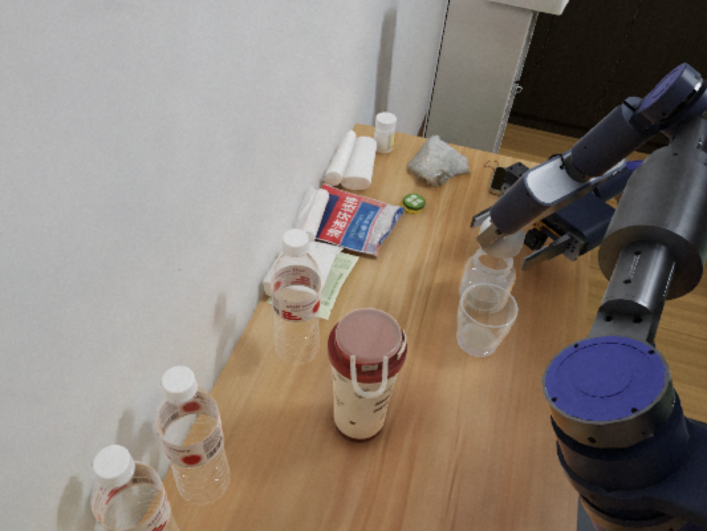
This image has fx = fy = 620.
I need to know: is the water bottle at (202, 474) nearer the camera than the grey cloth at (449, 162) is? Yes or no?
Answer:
Yes.
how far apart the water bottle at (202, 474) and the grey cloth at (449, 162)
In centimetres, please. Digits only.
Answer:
72.6
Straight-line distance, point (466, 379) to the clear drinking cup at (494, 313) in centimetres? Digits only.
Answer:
10.6
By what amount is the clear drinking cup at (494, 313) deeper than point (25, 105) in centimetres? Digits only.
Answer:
51.7
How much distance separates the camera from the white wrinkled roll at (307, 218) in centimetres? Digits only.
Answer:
101.3
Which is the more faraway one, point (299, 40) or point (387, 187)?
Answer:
point (387, 187)
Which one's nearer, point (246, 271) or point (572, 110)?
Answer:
point (246, 271)
